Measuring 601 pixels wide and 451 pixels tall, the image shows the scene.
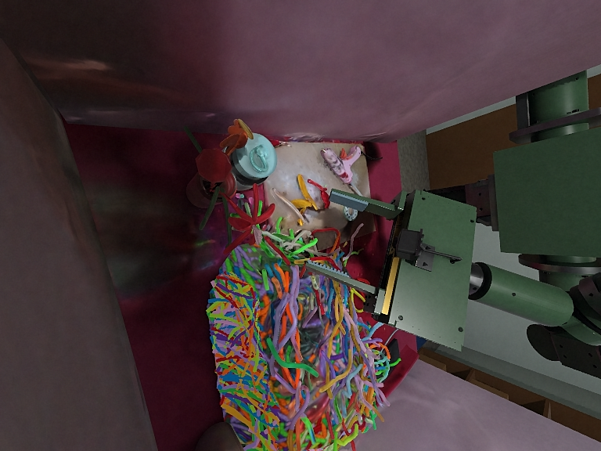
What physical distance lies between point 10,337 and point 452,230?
0.315 m

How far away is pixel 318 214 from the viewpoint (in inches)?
20.08

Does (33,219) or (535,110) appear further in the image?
(535,110)

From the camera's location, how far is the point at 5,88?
0.437 ft

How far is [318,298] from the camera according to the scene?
36.9cm

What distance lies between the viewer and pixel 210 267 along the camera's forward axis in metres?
0.362

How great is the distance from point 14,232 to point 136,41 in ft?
0.542

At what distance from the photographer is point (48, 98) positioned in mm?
232

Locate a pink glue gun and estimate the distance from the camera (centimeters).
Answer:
[332,161], 51.0 centimeters

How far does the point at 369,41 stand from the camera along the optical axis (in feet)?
0.727

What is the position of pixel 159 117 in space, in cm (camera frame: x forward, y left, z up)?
(28.8, 19.3, 14.7)

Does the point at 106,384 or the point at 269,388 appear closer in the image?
the point at 106,384

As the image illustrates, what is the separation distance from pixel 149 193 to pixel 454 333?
416 mm

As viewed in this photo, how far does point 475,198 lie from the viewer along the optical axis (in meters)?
0.768

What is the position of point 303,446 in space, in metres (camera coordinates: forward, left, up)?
(0.353, -0.005, -0.370)

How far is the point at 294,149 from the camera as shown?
47.3cm

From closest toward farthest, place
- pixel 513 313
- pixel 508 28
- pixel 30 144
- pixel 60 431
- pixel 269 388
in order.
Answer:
pixel 60 431
pixel 30 144
pixel 513 313
pixel 508 28
pixel 269 388

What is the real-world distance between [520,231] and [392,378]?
54.2cm
